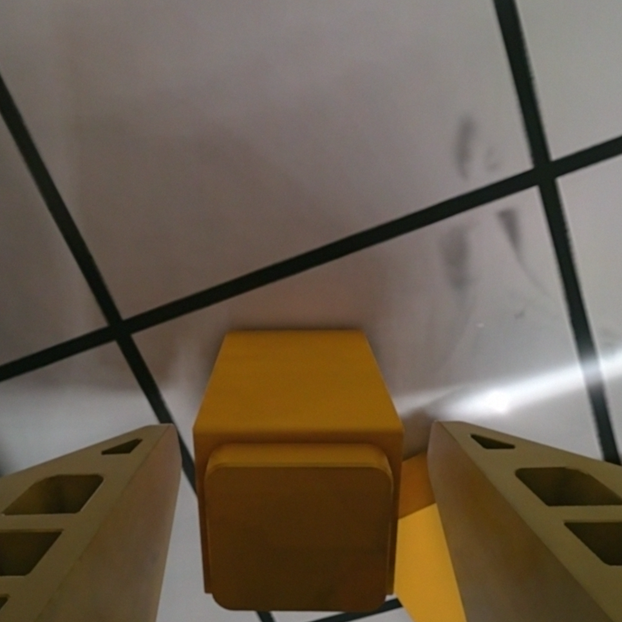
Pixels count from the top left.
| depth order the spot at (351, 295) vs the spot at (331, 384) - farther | spot at (351, 295) |
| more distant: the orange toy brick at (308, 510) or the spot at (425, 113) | spot at (425, 113) |
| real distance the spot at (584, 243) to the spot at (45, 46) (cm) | 12.0 |
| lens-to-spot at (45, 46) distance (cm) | 8.0 |
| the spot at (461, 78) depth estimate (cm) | 8.6 |
